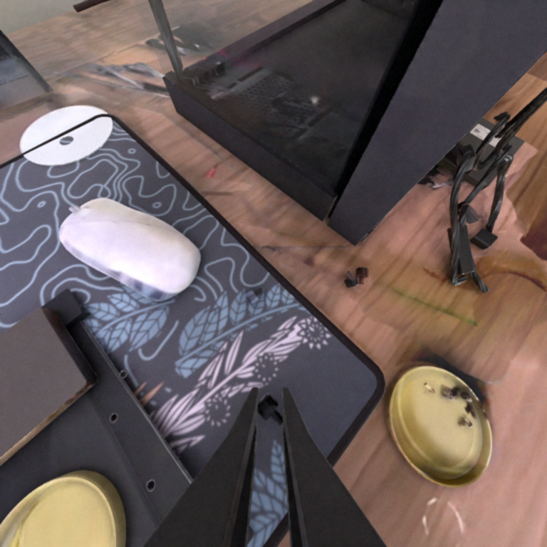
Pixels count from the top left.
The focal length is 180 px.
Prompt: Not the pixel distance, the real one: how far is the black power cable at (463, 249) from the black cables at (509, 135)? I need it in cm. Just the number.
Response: 8.8

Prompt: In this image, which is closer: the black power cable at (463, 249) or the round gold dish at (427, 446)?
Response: round gold dish

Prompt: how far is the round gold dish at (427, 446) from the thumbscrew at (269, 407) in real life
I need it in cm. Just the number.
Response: 12.6

